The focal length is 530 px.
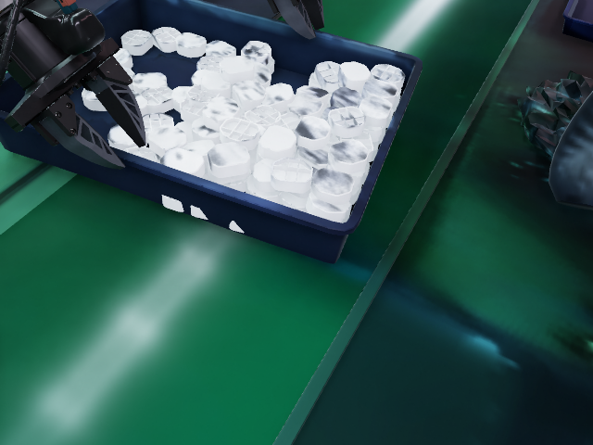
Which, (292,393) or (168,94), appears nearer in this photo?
(292,393)

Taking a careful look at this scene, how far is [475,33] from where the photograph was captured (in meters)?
0.944

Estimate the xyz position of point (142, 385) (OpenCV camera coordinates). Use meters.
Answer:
(-0.138, 0.145, 0.472)

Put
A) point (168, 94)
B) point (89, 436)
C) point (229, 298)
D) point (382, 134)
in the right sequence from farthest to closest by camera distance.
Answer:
point (168, 94), point (382, 134), point (229, 298), point (89, 436)

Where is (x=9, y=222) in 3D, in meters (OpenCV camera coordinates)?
(-0.318, 0.001, 0.586)

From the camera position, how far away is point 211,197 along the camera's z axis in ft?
1.831

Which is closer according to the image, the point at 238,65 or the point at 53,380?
the point at 53,380

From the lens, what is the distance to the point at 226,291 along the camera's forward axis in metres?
0.544

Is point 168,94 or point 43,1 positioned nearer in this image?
point 43,1

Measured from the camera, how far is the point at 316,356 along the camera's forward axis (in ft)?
1.645

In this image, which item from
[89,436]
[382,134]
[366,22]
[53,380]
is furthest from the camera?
[366,22]

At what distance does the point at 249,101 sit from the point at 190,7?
0.225m

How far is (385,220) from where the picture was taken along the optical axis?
0.625 m

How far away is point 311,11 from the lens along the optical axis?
757mm

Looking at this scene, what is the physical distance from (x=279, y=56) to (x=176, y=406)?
0.538 meters

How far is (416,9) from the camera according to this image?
0.993m

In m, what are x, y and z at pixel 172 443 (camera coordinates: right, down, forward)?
(-0.103, 0.184, 0.440)

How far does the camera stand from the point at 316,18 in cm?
76.0

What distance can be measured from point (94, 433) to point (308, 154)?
364 mm

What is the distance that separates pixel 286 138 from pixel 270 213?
128 millimetres

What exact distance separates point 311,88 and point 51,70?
35.1 cm

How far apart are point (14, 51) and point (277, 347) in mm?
357

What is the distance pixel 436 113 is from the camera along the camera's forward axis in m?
0.775
